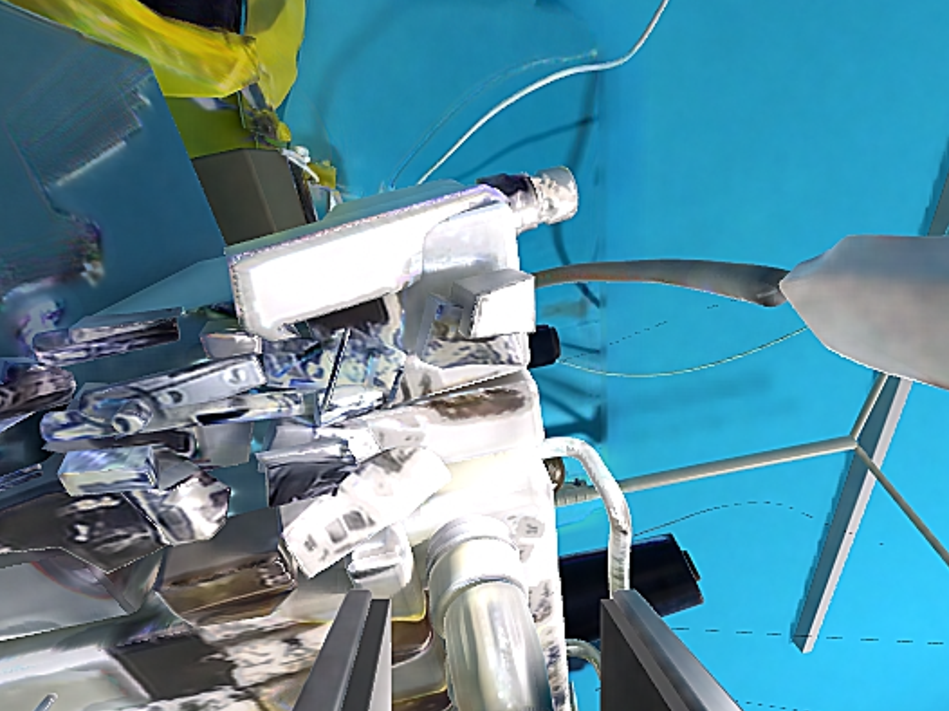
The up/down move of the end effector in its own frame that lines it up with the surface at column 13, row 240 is 3.0 inches up.
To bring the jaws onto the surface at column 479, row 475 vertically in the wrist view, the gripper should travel 1.0 inches up.
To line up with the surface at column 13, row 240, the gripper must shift left.
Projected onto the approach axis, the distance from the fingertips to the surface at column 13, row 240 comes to 0.8 inches.
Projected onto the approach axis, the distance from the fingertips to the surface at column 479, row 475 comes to 1.2 inches.
